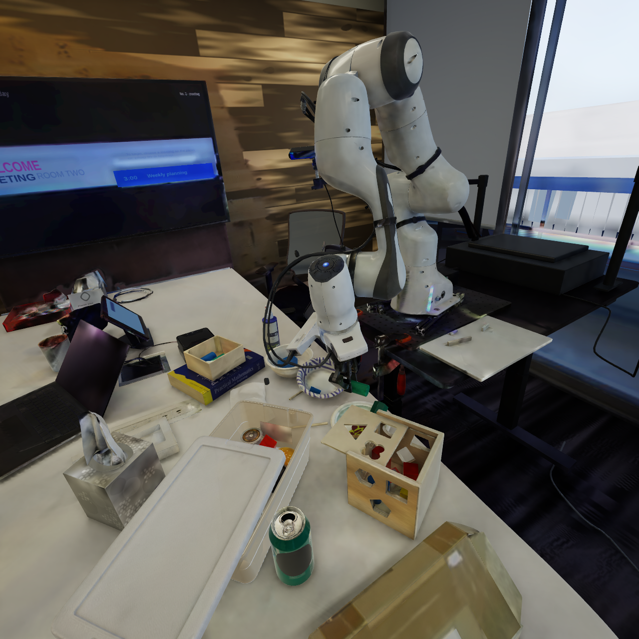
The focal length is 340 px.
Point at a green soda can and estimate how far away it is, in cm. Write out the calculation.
Pixel: (293, 556)
Edge pixels: (286, 506), (295, 585)
Span in the image = sqrt((295 - 286)**2 + (585 - 506)**2) = 80 px
Actual span ~ 12.5 cm
Depth = focal length * actual span / span in the image = 340 * 12.5 / 80 = 53.1 cm
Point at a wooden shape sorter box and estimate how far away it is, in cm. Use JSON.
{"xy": [429, 466], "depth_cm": 58.1}
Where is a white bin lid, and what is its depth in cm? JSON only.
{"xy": [227, 481], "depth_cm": 59.7}
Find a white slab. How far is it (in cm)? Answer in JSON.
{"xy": [462, 350], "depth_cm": 86.8}
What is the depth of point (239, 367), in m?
1.073
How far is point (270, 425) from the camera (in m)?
0.804
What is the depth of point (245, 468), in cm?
61.6
